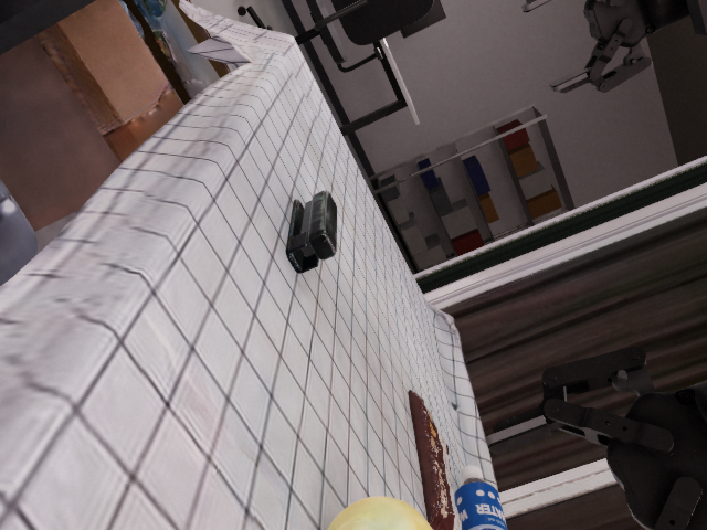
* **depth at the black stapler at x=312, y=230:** 57.4 centimeters
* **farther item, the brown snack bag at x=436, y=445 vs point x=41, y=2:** the brown snack bag at x=436, y=445
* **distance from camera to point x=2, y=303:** 28.3 centimeters
